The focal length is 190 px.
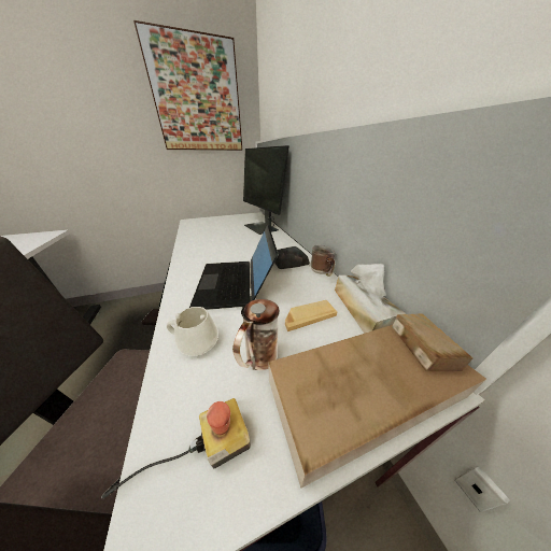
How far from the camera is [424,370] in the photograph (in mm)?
421

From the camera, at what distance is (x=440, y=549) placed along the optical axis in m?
0.668

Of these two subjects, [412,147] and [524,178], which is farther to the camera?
[412,147]

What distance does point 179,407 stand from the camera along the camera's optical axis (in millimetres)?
430

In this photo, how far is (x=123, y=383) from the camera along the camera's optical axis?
0.709 metres

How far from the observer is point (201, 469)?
0.344 meters

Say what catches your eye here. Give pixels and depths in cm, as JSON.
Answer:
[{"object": "yellow block", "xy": [312, 315], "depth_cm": 64.9}, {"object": "laptop", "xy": [230, 290], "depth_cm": 78.1}, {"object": "screen", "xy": [267, 179], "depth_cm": 127.1}, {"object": "dark pouch", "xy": [292, 255], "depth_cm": 94.9}, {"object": "container", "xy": [265, 349], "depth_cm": 46.9}, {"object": "tissue box", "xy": [366, 310], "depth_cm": 60.0}]

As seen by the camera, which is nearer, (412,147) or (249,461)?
(249,461)

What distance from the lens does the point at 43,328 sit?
0.614m

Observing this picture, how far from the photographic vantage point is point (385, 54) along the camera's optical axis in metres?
0.544

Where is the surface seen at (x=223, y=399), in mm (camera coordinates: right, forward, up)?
(-122, 443, -291)

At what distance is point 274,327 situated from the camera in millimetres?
458

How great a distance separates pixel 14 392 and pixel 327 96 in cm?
147.1

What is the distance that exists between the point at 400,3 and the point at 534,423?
1.034m

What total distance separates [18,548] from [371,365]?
70.0 centimetres

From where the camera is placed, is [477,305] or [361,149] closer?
[477,305]

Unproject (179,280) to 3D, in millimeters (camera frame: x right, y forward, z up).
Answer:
(-443, 873, -22)

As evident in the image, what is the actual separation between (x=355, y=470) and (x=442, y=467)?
1.762 feet
